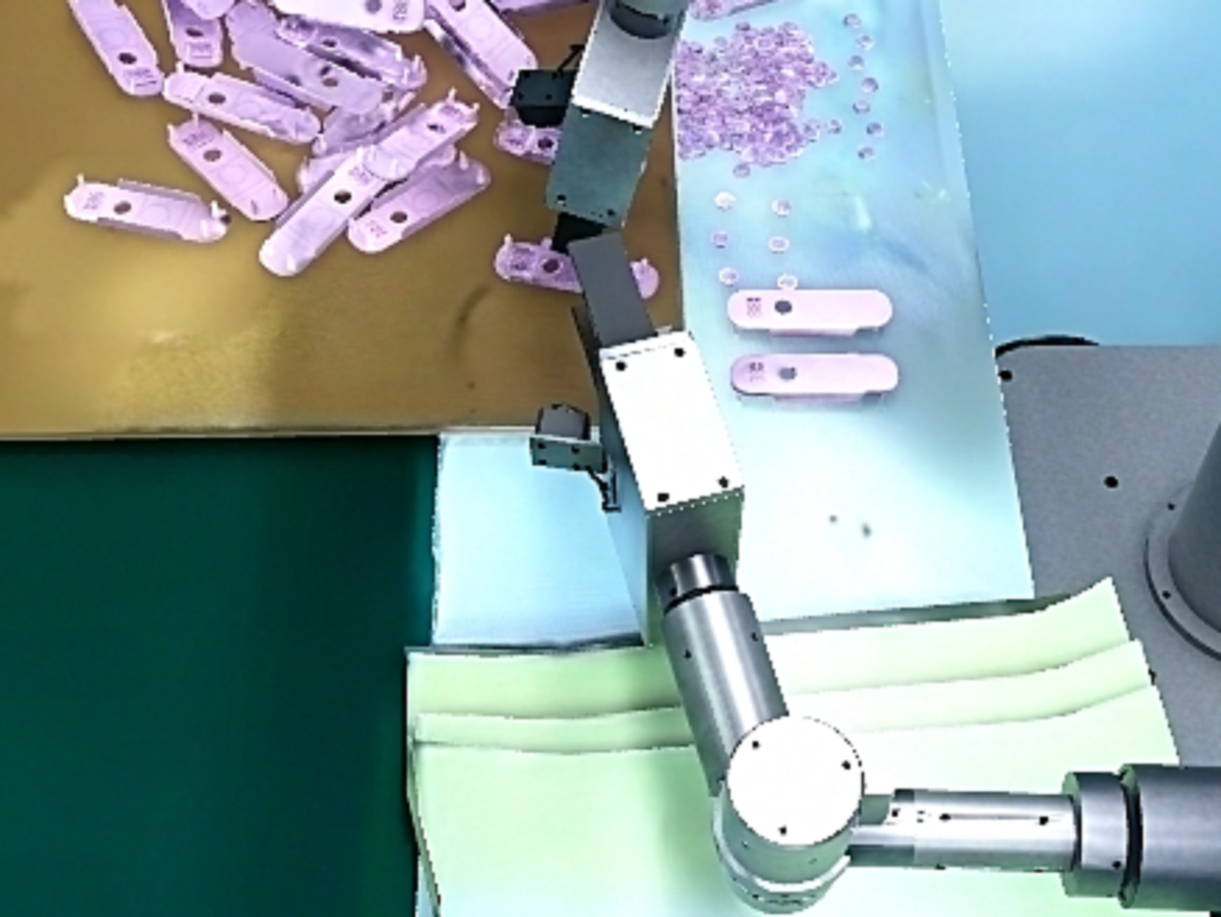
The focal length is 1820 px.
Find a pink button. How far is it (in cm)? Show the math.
Pixel: (728, 112)
Edges: (674, 98), (805, 98)
Size in pixels = 805 - 674 = 131 px
Physical size ~ 8.4 cm
Depth = focal length * physical size / size in pixels = 1820 * 8.4 / 131 = 116.7 cm
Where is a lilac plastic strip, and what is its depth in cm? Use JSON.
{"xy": [299, 235], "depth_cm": 106.4}
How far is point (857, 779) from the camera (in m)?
0.70
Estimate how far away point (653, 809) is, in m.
0.88
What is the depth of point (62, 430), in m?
0.98
